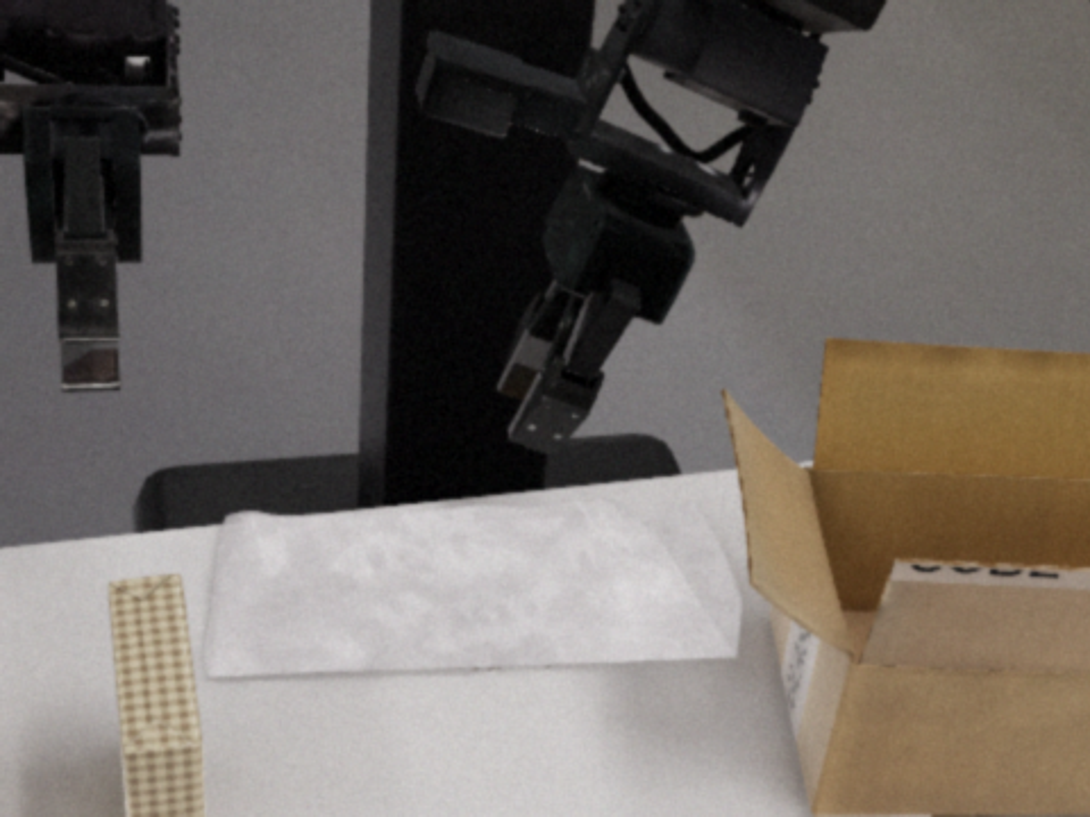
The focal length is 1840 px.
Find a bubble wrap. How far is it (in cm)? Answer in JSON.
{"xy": [487, 607], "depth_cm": 94.0}
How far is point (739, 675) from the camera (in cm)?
93.7
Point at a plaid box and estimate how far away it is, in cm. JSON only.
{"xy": [151, 743], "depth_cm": 71.5}
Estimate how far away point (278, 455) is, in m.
2.269
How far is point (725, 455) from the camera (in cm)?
239.2
